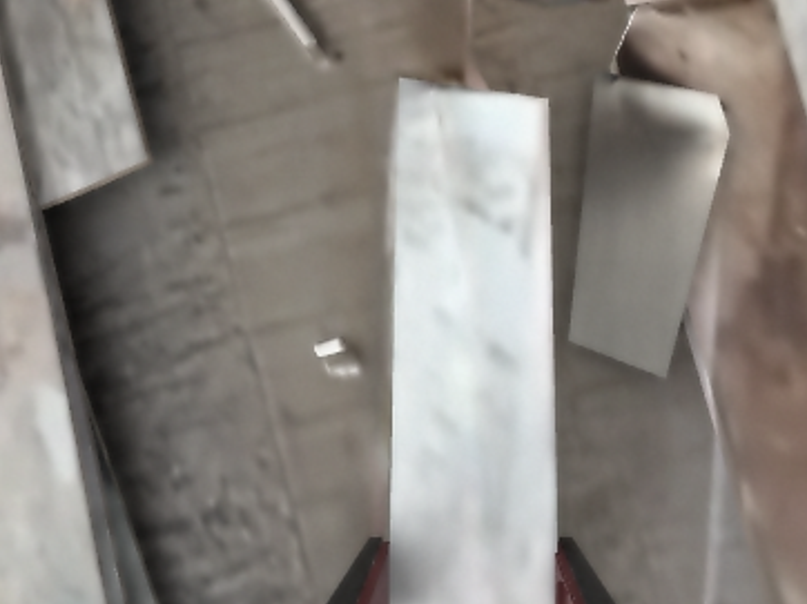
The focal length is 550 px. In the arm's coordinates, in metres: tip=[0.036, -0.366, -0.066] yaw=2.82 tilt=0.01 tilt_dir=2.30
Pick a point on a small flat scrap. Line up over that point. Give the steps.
Small flat scrap: pixel (649, 277)
Where the gripper would land: (470, 539)
Gap right in the image: about 0.065 m
Gap up in the image: about 0.098 m
Image right, in the arm's axes = (cos(yaw), sin(yaw)) = (cos(2.82), sin(2.82)) = (-0.949, 0.316)
Image up, in the arm's axes = (-sin(yaw), cos(yaw)) = (-0.316, -0.949)
Move = gap right * image right + gap up * image up = 0.065 * (-0.949, 0.316) + 0.098 * (-0.316, -0.949) = (-0.093, -0.072) m
Goal = tip + move = (0.036, -0.366) + (-0.093, -0.072) = (-0.057, -0.438) m
Distance to move = sqrt((-0.093)^2 + (-0.072)^2) = 0.118 m
Lined up before the move (within 0.02 m)? 0.118 >= 0.02, so no
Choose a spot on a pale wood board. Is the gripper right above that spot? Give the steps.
Pale wood board: pixel (74, 105)
Where the gripper would land: (470, 539)
Gap right in the image: about -0.148 m
Gap up in the image: about 0.162 m
Image right, in the arm's axes = (cos(yaw), sin(yaw)) = (cos(2.82), sin(2.82)) = (-0.949, 0.316)
Image up, in the arm's axes = (-sin(yaw), cos(yaw)) = (-0.316, -0.949)
Move = gap right * image right + gap up * image up = -0.148 * (-0.949, 0.316) + 0.162 * (-0.316, -0.949) = (0.089, -0.201) m
Goal = tip + move = (0.036, -0.366) + (0.089, -0.201) = (0.125, -0.567) m
Distance to move = sqrt(0.089^2 + (-0.201)^2) = 0.220 m
Lined up (within 0.02 m)? 0.220 >= 0.02, so no
